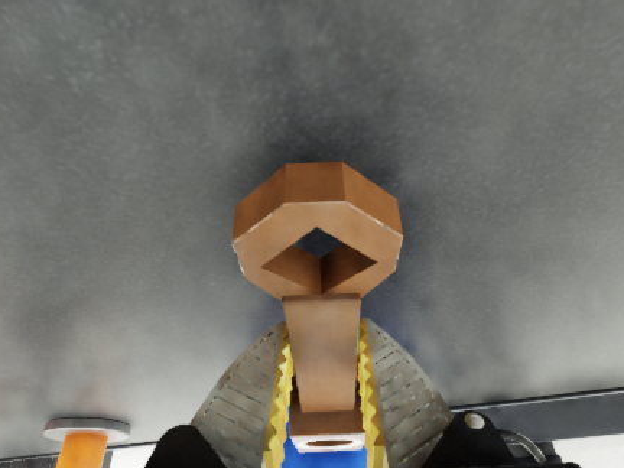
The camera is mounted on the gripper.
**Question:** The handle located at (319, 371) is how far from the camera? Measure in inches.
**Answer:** 4.2

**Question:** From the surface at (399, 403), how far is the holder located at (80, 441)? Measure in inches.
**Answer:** 11.1

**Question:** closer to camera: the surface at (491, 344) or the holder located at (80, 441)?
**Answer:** surface at (491, 344)

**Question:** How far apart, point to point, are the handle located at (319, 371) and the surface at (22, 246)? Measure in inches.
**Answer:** 3.6

